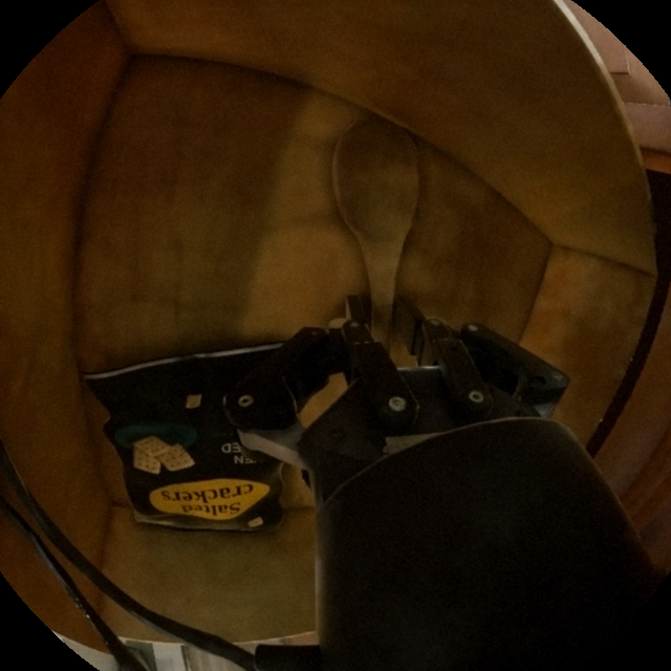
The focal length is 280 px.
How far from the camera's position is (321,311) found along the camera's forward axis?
0.169m

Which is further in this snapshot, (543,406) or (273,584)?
(273,584)

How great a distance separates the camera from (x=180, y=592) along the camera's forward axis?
4.75 inches

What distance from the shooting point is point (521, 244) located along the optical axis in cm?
21.4

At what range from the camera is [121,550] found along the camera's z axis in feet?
0.417

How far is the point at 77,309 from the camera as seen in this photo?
112 mm

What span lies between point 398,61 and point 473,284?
6.82 inches

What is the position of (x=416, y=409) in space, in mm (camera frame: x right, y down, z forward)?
(23, 21, 76)

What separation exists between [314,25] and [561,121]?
0.349 ft

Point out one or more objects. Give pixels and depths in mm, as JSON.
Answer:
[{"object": "wooden spoon", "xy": [382, 213], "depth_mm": 148}]

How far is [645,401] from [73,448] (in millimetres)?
306

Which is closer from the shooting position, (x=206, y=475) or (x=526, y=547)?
(x=526, y=547)

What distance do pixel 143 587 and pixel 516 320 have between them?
0.405 meters

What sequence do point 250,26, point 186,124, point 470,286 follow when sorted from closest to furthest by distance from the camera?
1. point 250,26
2. point 186,124
3. point 470,286

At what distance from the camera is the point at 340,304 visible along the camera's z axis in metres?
0.172

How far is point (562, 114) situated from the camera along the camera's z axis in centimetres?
6.2

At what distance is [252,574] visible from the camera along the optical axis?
0.159m

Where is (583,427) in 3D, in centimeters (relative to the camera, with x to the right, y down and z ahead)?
(23.3, 8.6, 18.4)
